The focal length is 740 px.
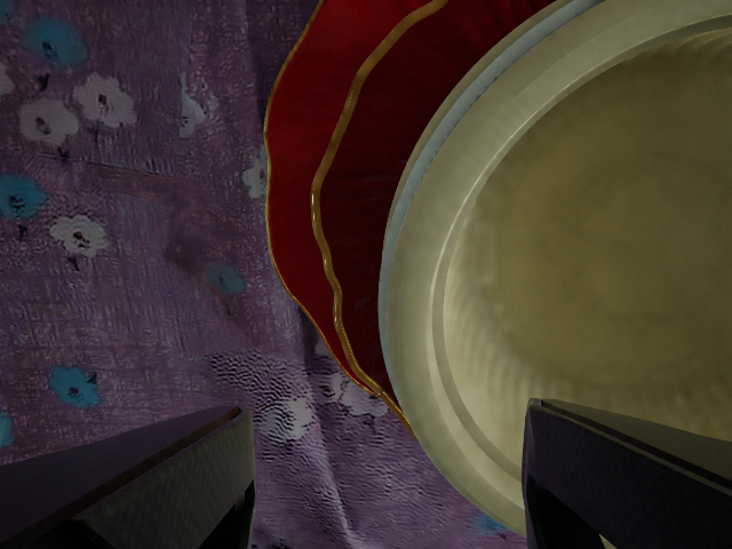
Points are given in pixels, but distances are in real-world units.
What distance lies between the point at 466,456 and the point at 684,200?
0.304ft

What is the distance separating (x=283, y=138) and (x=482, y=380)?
10.3 centimetres

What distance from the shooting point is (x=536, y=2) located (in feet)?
0.65

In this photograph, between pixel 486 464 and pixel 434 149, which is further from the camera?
pixel 486 464

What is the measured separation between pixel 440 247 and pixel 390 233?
1.5 cm

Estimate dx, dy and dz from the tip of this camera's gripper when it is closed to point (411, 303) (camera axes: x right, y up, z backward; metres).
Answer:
(0.006, 0.019, -0.061)

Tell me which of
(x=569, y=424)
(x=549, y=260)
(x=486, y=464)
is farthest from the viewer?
(x=549, y=260)

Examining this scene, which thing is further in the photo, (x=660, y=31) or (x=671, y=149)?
(x=671, y=149)

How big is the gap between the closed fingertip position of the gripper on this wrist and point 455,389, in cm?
8.4

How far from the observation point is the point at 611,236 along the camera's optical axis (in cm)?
20.7

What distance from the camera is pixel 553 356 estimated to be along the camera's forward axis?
8.84 inches

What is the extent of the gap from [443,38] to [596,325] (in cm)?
9.4

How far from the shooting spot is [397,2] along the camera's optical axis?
25.3 cm

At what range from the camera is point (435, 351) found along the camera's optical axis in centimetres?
17.8

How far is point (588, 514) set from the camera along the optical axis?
7.0 centimetres

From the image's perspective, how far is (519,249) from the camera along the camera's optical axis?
209 mm

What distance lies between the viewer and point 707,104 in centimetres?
19.3

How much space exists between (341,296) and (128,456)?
0.16 metres

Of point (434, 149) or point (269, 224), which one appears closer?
point (434, 149)

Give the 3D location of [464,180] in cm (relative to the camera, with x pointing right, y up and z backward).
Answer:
(2.0, 1.9, -15.1)

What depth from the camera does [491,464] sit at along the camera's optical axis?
19.1 cm

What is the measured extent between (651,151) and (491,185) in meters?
0.04

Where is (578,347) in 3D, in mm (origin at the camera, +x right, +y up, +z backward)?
(64, -22, -224)

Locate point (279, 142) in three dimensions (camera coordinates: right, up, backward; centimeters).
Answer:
(-2.8, 4.3, -24.3)

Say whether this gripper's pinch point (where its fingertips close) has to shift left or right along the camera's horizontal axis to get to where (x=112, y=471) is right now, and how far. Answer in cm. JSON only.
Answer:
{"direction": "left", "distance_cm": 2.2}

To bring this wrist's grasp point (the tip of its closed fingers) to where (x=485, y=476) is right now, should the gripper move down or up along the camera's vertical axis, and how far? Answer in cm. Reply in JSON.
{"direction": "down", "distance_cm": 2.5}

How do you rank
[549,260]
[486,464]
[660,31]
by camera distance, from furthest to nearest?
[549,260], [486,464], [660,31]
